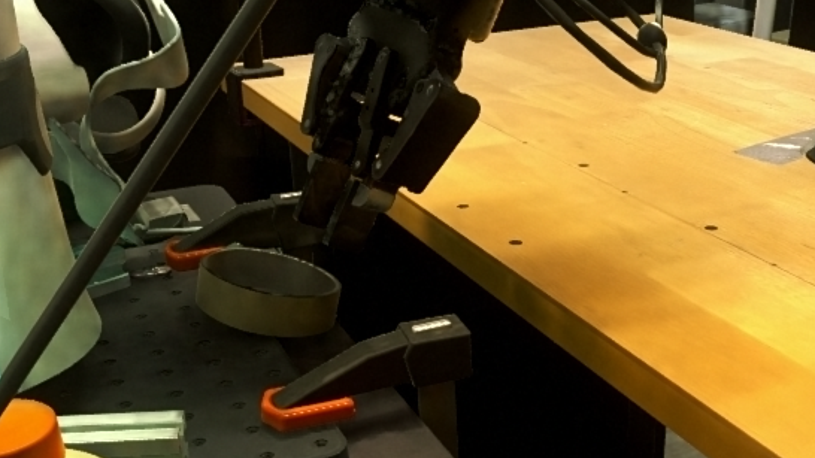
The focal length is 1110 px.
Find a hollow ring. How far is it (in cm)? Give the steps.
Location: (260, 318)
Edge pixels: (198, 277), (337, 309)
Size in pixels = √((337 - 198)² + (309 - 277)²) = 143 px
Actual size ≈ 8.0 cm
Depth = focal length × actual size / size in pixels = 1110 × 8.0 / 143 = 62.1 cm
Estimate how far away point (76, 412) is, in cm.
54.0
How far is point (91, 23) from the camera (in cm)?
74.5
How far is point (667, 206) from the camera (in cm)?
77.7
